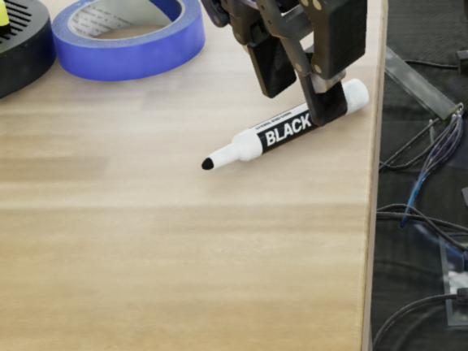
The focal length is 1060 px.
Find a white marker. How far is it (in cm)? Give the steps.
Location: (299, 119)
Opposite edges: (251, 126), (264, 153)
Span in pixels = sqrt((264 - 251)^2 + (153 - 126)^2) = 30 px
Actual span: about 1.7 cm
Depth = focal length * actual span / span in pixels = 1060 * 1.7 / 30 = 60.1 cm
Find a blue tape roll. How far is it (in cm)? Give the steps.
Location: (78, 36)
Opposite edges: (54, 40), (205, 40)
Span in pixels = 205 - 54 = 151 px
Actual span: about 10.1 cm
Depth = focal length * actual span / span in pixels = 1060 * 10.1 / 151 = 70.9 cm
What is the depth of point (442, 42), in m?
2.416
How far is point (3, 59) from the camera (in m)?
0.683
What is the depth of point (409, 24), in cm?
251.1
